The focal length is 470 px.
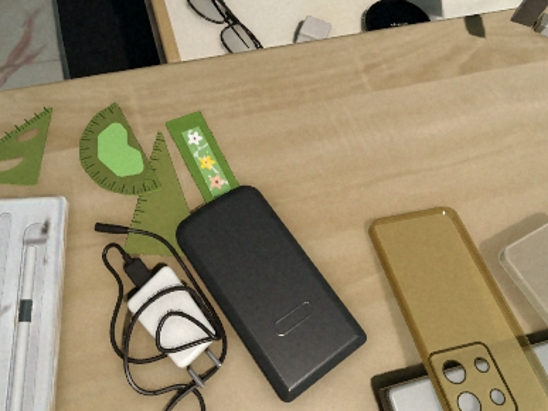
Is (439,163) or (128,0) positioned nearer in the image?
(439,163)

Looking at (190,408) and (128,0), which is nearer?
(190,408)

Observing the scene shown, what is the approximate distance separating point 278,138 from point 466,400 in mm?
251

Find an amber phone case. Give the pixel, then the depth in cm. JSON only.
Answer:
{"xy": [425, 255], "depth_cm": 39.4}

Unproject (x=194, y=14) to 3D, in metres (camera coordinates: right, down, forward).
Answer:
(-0.100, -0.240, 0.578)

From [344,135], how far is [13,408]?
336 millimetres

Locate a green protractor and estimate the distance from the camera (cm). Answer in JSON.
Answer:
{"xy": [104, 142], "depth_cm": 39.5}

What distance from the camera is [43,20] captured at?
1.315 metres

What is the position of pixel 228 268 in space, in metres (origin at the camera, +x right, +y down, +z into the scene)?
(-0.035, 0.048, 0.357)

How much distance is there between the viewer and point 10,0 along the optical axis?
132.4cm

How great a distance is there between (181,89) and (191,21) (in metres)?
0.189

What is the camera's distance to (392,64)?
0.474m

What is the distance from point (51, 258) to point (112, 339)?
0.249ft

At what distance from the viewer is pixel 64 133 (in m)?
0.396

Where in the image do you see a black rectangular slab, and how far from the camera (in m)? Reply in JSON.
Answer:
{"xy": [247, 278], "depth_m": 0.357}

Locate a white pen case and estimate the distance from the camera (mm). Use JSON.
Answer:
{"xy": [29, 350], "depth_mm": 322}

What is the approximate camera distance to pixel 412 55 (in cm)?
48.1

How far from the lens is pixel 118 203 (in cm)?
38.1

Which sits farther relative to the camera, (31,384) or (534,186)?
(534,186)

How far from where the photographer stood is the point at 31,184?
373 mm

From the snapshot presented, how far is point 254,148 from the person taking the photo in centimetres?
41.7
